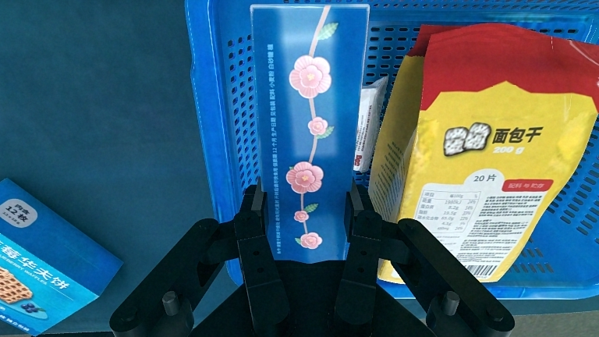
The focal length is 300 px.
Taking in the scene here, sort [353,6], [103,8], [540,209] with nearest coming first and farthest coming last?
1. [353,6]
2. [540,209]
3. [103,8]

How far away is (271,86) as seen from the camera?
0.14 m

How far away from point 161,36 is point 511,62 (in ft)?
0.87

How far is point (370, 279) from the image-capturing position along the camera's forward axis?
0.11 metres

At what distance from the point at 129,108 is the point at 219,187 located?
0.509ft

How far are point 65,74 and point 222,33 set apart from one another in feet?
0.67

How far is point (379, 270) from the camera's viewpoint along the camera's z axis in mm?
245

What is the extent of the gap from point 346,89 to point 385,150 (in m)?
0.11

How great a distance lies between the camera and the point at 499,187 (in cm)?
18.9

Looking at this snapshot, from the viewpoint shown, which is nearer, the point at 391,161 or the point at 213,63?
the point at 213,63

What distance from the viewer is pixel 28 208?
339 mm

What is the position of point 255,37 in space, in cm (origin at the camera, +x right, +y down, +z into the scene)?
(-1.9, -5.6, 13.0)

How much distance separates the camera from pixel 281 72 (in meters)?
0.14

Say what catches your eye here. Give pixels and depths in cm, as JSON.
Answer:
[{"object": "long blue box", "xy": [312, 54], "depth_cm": 13.3}]

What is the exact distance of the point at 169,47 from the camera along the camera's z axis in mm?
269

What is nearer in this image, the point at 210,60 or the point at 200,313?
the point at 210,60

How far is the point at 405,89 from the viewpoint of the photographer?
203 mm

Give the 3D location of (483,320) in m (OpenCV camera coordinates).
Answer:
(0.061, 0.050, 0.100)
